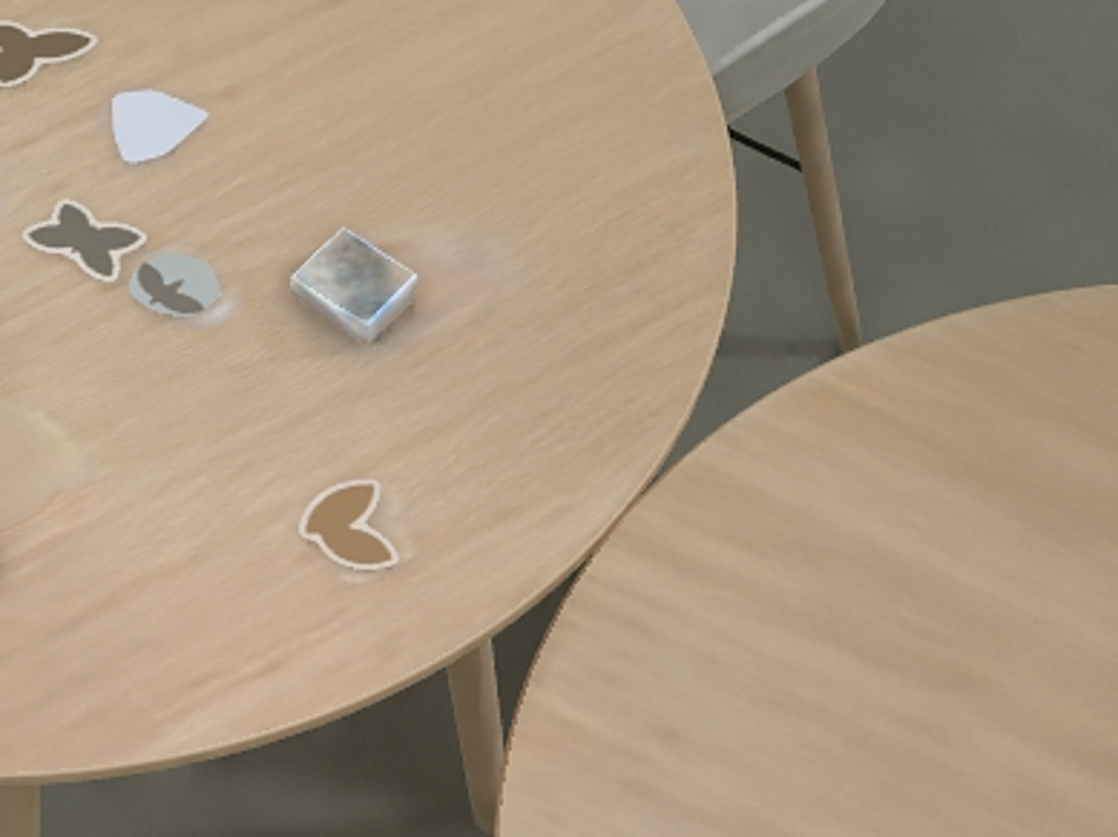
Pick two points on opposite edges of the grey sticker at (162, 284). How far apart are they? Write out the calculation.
Real span ≈ 5.5 cm
Edges: (129, 284), (218, 284)
Span in pixels = 218 − 129 = 89 px
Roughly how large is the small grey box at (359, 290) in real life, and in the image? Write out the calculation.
Real span ≈ 6.6 cm
Edges: (310, 257), (399, 316)
Span in pixels = √((399 − 310)² + (316 − 257)²) = 107 px
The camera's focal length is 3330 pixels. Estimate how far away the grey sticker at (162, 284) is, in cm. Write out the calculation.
Depth = focal length × real span ÷ span in pixels = 3330 × 5.5 ÷ 89 = 205.8 cm
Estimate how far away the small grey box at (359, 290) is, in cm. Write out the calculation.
Depth = focal length × real span ÷ span in pixels = 3330 × 6.6 ÷ 107 = 205.4 cm
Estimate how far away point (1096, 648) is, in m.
1.90
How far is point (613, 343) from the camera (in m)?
2.02
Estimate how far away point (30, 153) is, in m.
2.10
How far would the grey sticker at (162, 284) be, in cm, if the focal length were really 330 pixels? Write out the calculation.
Depth = focal length × real span ÷ span in pixels = 330 × 5.5 ÷ 89 = 20.4 cm
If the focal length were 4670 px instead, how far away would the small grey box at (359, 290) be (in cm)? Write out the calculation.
Depth = focal length × real span ÷ span in pixels = 4670 × 6.6 ÷ 107 = 288.1 cm
